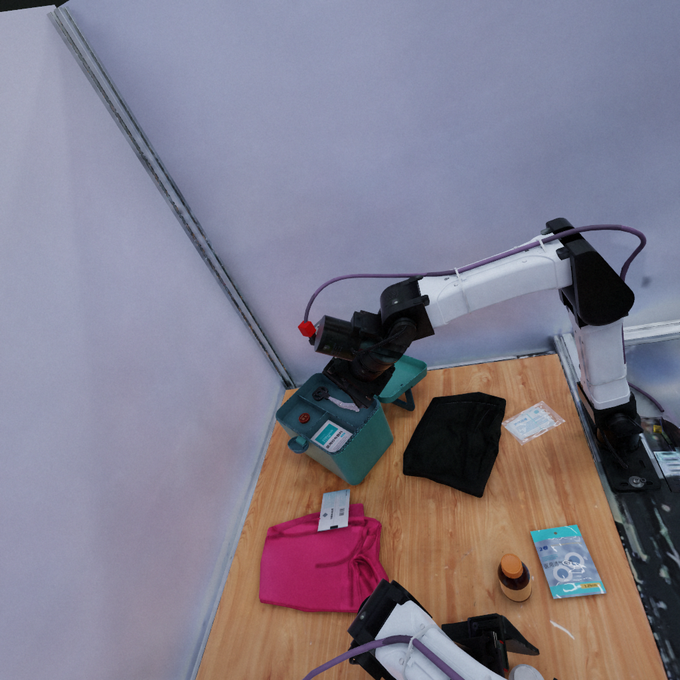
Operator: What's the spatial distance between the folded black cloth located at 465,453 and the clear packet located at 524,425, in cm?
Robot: 14.0
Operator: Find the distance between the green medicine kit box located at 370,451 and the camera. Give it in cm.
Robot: 87.6
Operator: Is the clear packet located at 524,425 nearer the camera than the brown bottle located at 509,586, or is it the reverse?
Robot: brown bottle
